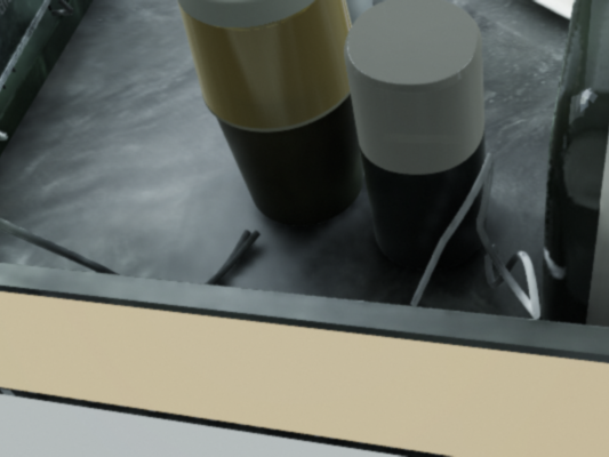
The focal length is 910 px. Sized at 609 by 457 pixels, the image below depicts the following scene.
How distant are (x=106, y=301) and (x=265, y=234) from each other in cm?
15.0

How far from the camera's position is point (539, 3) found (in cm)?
77.6

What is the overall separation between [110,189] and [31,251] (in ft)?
0.266

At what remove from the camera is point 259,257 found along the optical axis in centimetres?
67.4

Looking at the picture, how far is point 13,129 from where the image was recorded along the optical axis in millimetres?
777

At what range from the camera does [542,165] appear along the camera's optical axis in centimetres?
68.4

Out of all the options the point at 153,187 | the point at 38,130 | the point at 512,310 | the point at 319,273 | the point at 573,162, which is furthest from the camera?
the point at 38,130

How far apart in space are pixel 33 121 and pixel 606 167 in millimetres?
538

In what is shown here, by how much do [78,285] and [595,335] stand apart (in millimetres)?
298

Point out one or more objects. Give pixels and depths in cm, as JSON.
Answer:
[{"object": "bent wire", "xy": [530, 306], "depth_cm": 53.7}]

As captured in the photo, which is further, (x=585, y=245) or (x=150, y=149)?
(x=150, y=149)

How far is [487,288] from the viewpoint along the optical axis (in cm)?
62.3

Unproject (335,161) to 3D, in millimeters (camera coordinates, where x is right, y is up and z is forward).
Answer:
(22, 47, 637)

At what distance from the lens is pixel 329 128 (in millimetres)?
609

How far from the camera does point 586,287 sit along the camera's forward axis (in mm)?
521

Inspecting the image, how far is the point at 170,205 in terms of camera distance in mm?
723

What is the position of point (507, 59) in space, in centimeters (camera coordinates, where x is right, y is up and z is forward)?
(17.0, 14.1, 76.3)

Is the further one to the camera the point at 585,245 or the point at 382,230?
the point at 382,230
